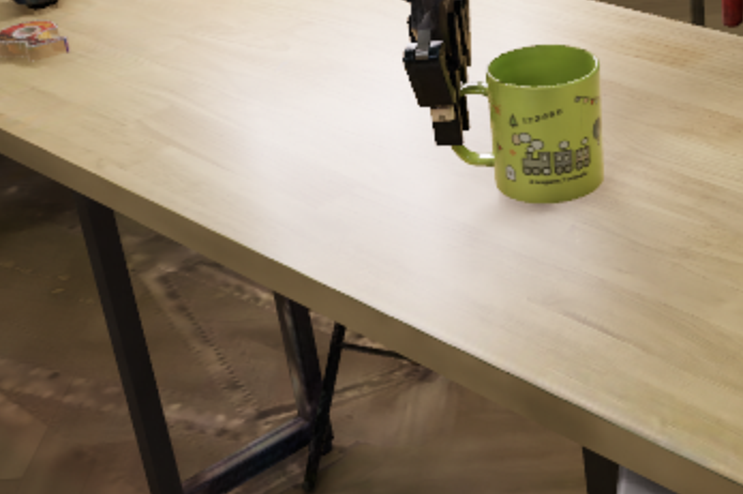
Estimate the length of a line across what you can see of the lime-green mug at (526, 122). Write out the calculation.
Actual size ~ 12.3 cm
Opposite edges: (526, 47), (526, 203)
Apparent size = 203 - 47 = 156 px
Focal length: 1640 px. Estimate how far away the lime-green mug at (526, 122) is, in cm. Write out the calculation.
Distance from the camera = focal length * actual size / apparent size = 1640 * 12.3 / 156 = 129.3 cm
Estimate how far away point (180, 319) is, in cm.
251.6
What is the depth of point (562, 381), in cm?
102.0
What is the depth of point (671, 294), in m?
1.100
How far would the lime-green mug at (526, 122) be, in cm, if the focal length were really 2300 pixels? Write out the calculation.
Distance from the camera = focal length * actual size / apparent size = 2300 * 12.3 / 156 = 181.3 cm
